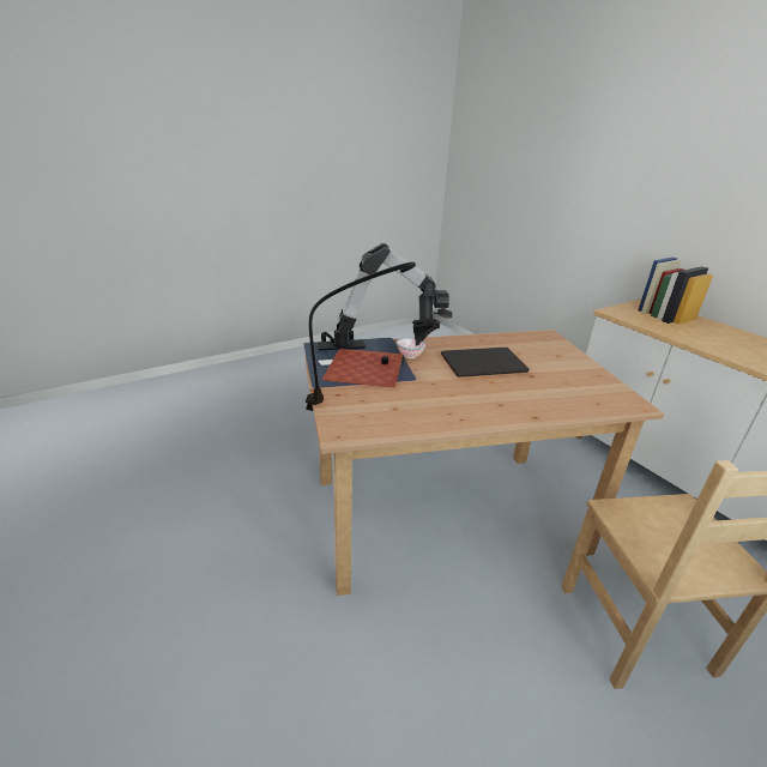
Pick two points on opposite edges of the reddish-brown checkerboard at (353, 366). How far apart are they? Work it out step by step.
Real size ≈ 27.4 cm
Edge pixels: (329, 364), (398, 370)
Size in pixels = sqrt((398 - 329)^2 + (370 - 364)^2) = 69 px
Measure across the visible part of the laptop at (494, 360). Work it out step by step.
Real size ≈ 31.1 cm
Edge pixels: (448, 364), (521, 359)
Size in pixels = sqrt((521 - 448)^2 + (364 - 359)^2) = 73 px
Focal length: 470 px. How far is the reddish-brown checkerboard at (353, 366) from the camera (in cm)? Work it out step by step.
Depth = focal length * real size / size in pixels = 470 * 27.4 / 69 = 186.6 cm
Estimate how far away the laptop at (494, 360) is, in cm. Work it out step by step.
Depth = focal length * real size / size in pixels = 470 * 31.1 / 73 = 200.2 cm
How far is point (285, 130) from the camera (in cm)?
296.6
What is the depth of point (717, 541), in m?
1.22
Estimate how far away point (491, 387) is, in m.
1.75
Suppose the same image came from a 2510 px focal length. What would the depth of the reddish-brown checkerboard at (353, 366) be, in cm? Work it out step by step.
Depth = focal length * real size / size in pixels = 2510 * 27.4 / 69 = 996.7 cm
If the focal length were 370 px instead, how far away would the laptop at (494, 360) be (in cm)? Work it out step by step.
Depth = focal length * real size / size in pixels = 370 * 31.1 / 73 = 157.6 cm
